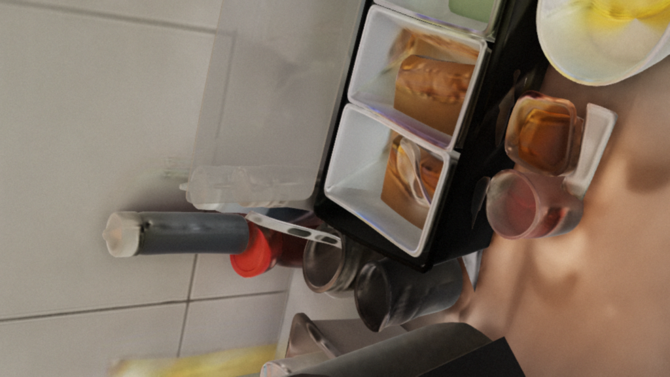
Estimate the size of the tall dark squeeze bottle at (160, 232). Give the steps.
Physical span ≈ 14.9 cm
Opposite edges: (102, 234), (249, 231)
Apparent span = √((249 - 102)² + (234 - 231)²) = 147 px
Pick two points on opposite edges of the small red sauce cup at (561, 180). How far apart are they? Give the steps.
Physical span ≈ 10.3 cm
Opposite edges: (495, 231), (605, 147)
Apparent span = √((605 - 495)² + (231 - 147)²) = 138 px
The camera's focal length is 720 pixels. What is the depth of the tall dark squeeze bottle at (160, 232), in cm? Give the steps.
Distance from the camera = focal length × physical span / apparent span = 720 × 14.9 / 147 = 73.0 cm
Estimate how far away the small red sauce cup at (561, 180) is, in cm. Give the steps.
Distance from the camera = focal length × physical span / apparent span = 720 × 10.3 / 138 = 53.7 cm
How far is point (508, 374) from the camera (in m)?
0.219
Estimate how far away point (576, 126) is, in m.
0.526
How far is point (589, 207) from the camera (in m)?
0.560
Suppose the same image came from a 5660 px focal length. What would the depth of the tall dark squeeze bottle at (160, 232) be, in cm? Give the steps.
Distance from the camera = focal length × physical span / apparent span = 5660 × 14.9 / 147 = 573.7 cm
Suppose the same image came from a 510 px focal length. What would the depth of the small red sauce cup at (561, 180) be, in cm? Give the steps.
Distance from the camera = focal length × physical span / apparent span = 510 × 10.3 / 138 = 38.1 cm
